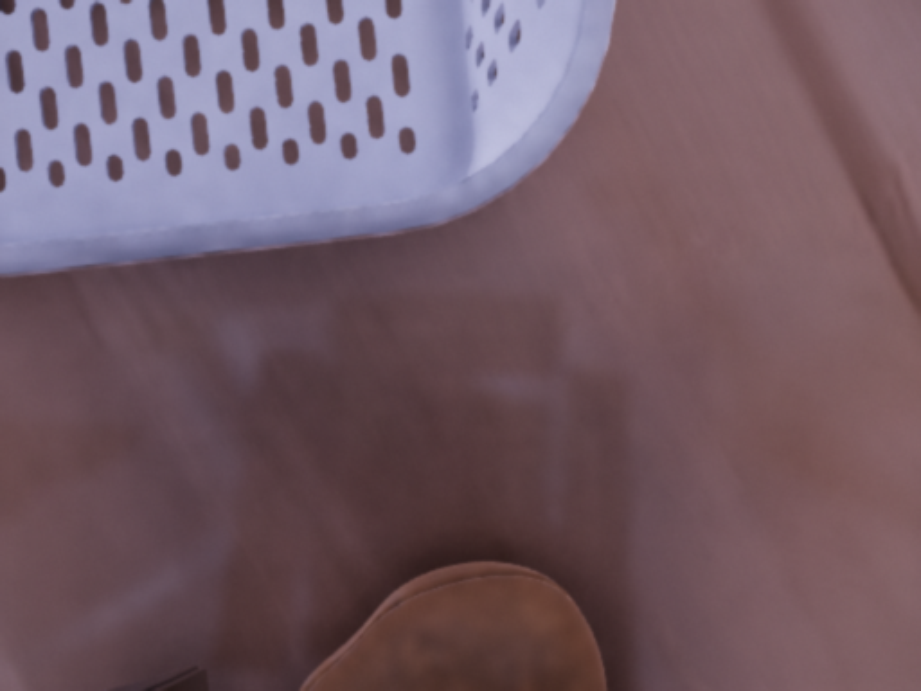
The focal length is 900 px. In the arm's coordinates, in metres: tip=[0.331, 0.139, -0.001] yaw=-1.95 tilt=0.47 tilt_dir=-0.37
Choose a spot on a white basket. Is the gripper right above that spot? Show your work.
White basket: pixel (526, 119)
Going straight down, the gripper lands at: (422, 657)
Gap right in the image ≈ 0.008 m
Gap up in the image ≈ 0.093 m
Image right, in the arm's axes = (cos(yaw), sin(yaw)) = (cos(-1.95), sin(-1.95)) = (-0.370, -0.929)
Image up, in the arm's axes = (-sin(yaw), cos(yaw)) = (0.929, -0.370)
Move = gap right * image right + gap up * image up = 0.008 * (-0.370, -0.929) + 0.093 * (0.929, -0.370) = (0.083, -0.042) m
Goal = tip + move = (0.331, 0.139) + (0.083, -0.042) = (0.414, 0.097) m
Distance to move = sqrt(0.083^2 + (-0.042)^2) = 0.093 m
Lined up (within 0.02 m)? 0.093 >= 0.02, so no
